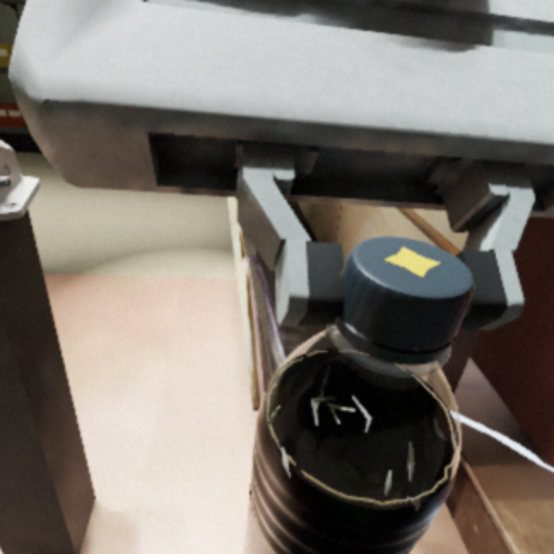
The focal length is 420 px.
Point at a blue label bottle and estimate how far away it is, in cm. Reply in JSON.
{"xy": [329, 455], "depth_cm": 10.6}
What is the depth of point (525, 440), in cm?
99.7
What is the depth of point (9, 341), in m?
0.57
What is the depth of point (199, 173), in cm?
13.2
